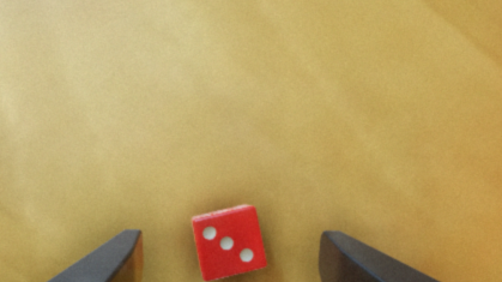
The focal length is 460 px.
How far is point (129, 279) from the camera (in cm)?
8.9
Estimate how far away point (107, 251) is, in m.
0.090
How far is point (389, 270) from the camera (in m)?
0.082
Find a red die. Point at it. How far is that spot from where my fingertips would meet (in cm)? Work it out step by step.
Where the fingertips would meet: pixel (231, 251), depth ≈ 10.9 cm
Red die: pixel (216, 233), depth ≈ 10.6 cm
Ahead = object depth - fingertip depth = 10.6 - 10.9 = -0.3 cm
Right of the fingertips ≈ -0.4 cm
Down from the fingertips ≈ -0.5 cm
Straight-line distance = sqrt(ahead^2 + right^2 + down^2) = sqrt((-0.3)^2 + (-0.4)^2 + (-0.5)^2) = 0.7 cm
